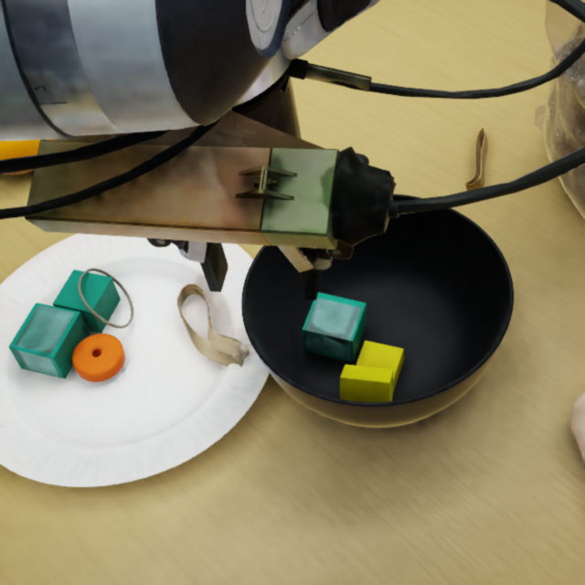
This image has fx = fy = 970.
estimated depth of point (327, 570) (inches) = 22.3
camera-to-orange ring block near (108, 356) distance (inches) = 26.2
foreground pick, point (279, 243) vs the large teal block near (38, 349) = point (279, 243)
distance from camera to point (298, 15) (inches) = 16.6
